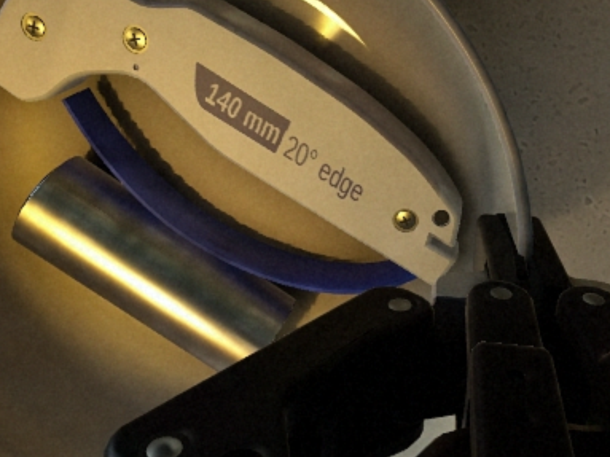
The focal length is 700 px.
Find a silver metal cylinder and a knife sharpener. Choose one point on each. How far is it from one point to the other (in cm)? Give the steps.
Silver metal cylinder: pixel (150, 253), depth ≈ 20.1 cm
Knife sharpener: pixel (381, 160), depth ≈ 18.8 cm
Difference across the image ≈ 7.1 cm
Depth difference = 20.1 − 18.8 = 1.3 cm
Distance = √(difference across the image² + depth difference²) = √(7.1² + 1.3²) = 7.2 cm
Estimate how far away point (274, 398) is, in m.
0.096
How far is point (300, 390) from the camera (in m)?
0.099
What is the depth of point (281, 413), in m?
0.094
